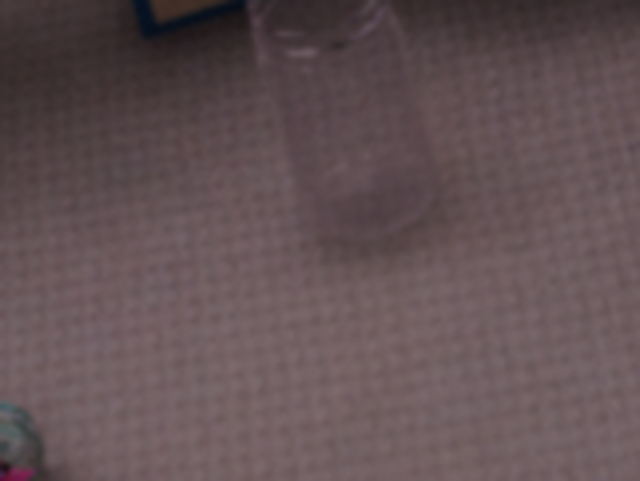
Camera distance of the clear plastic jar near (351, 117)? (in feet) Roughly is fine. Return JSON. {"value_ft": 5}
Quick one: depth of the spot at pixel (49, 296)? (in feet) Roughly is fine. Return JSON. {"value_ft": 5}
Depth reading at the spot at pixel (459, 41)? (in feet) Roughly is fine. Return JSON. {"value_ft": 5}
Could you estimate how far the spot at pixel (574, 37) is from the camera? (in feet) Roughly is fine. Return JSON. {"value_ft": 5}
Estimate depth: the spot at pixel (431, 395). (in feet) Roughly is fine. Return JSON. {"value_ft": 5}
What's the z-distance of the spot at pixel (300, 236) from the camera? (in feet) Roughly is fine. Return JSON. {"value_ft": 5}
